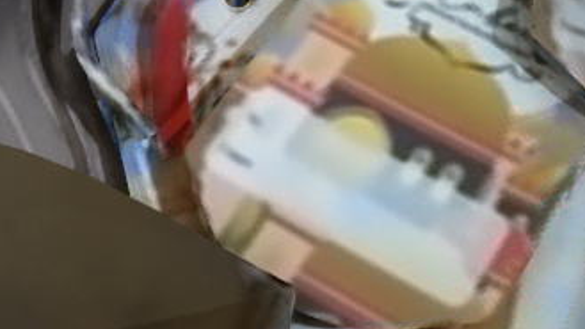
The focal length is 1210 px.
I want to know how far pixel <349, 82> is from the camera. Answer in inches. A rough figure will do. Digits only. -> 8
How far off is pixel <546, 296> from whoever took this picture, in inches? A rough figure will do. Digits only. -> 8
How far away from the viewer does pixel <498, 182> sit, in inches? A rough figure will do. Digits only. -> 8
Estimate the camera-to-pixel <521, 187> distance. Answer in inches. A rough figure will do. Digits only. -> 8
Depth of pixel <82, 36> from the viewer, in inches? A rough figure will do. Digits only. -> 9
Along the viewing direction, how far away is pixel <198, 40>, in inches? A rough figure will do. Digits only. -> 9
